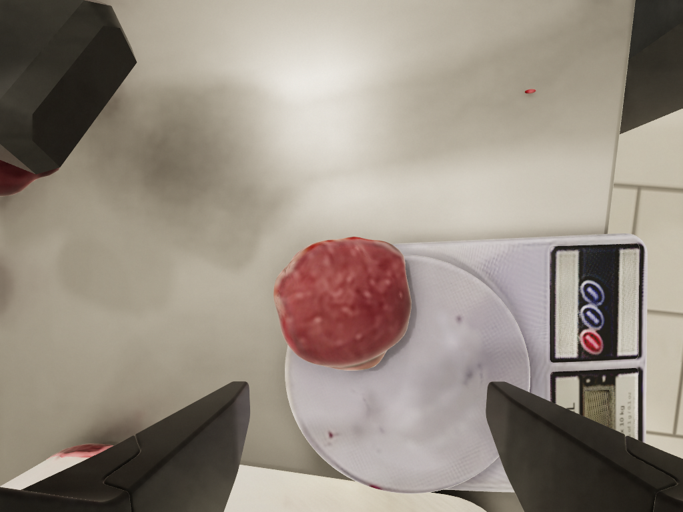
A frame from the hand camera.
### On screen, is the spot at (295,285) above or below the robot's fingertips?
Above

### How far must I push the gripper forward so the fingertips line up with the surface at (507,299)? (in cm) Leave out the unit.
13.7

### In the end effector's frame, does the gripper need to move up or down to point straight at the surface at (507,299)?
down

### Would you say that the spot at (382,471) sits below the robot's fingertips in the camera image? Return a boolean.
True

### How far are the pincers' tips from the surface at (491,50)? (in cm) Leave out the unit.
24.4

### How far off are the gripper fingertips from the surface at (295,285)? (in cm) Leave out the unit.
10.7

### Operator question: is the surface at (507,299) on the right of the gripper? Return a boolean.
True

